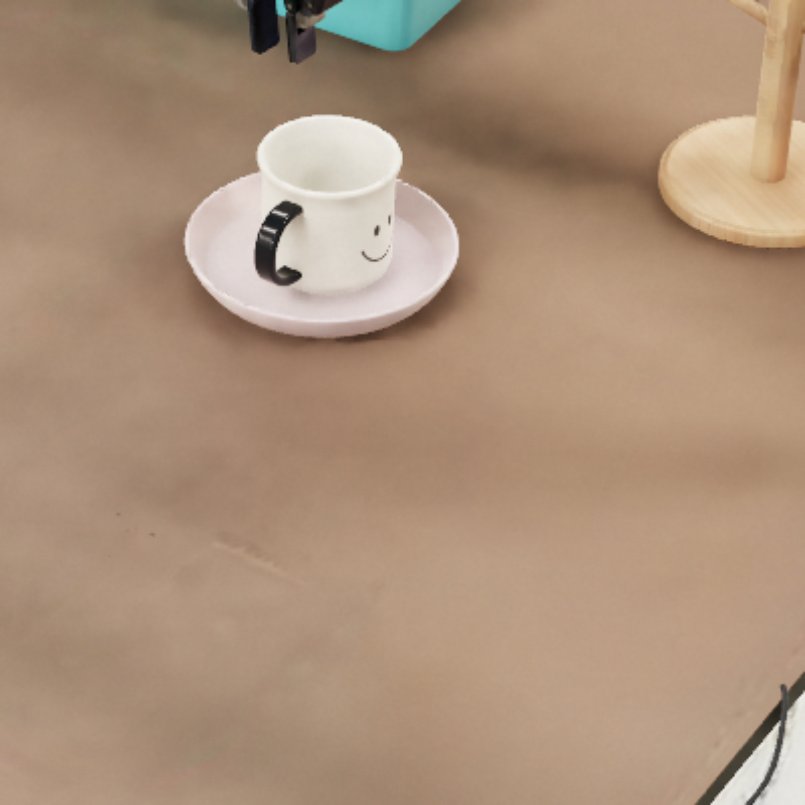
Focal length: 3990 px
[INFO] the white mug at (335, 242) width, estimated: 0.1 metres.
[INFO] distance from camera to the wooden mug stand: 2.7 metres.
